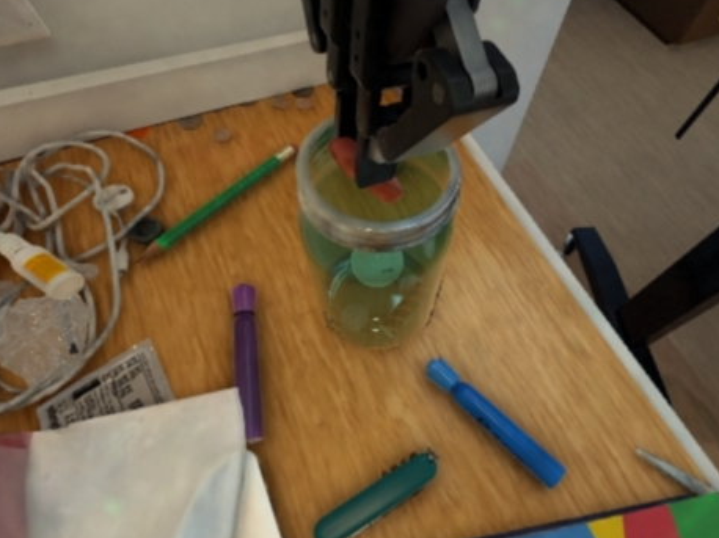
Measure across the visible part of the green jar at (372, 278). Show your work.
Physical size ≈ 8.7 cm
Edge pixels: (309, 275), (442, 283)
Size in pixels = √((442 - 309)² + (283 - 275)²) = 133 px
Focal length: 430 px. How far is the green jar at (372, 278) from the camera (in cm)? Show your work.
Distance = focal length × physical size / size in pixels = 430 × 8.7 / 133 = 28.1 cm
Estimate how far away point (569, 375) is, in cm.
35.6
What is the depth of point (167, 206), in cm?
39.5
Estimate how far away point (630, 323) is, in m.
1.001
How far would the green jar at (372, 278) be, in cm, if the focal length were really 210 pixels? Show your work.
Distance = focal length × physical size / size in pixels = 210 × 8.7 / 133 = 13.7 cm
